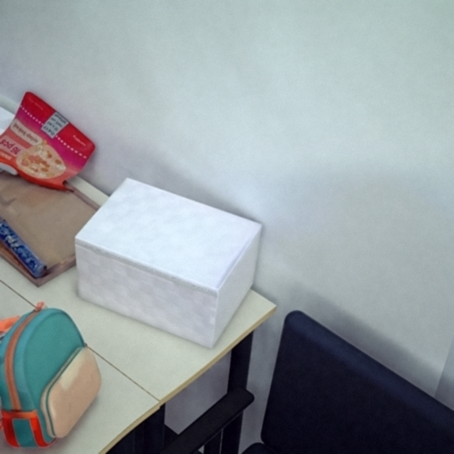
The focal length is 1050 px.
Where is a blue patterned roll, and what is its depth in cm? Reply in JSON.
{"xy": [30, 257], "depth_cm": 239.7}
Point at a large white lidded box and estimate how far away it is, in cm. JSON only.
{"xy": [205, 250], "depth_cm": 226.3}
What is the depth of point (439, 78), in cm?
182.5
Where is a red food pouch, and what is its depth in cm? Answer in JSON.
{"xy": [38, 142], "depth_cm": 265.0}
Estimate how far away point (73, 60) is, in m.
2.534
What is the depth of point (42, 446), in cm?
201.7
